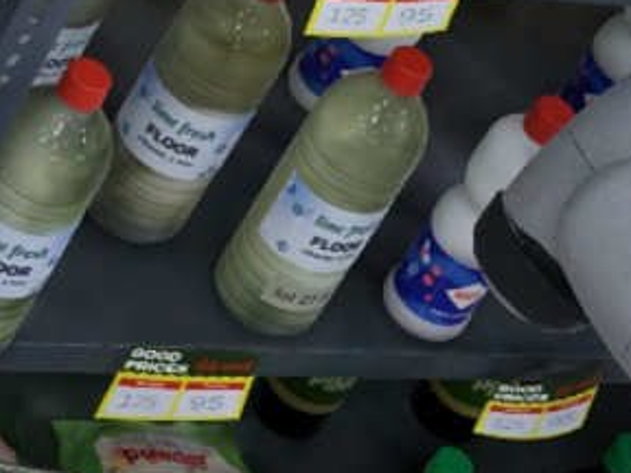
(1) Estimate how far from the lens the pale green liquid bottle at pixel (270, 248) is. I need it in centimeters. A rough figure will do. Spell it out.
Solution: Two hundred forty-nine centimetres
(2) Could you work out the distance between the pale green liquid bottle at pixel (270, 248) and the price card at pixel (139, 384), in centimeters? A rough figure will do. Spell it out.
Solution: Thirteen centimetres
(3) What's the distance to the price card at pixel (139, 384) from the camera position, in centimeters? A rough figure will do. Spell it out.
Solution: Two hundred fifty centimetres
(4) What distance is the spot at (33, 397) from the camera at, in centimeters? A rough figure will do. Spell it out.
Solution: Two hundred ninety-six centimetres
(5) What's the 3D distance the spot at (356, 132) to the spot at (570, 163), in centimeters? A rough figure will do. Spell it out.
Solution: Nineteen centimetres
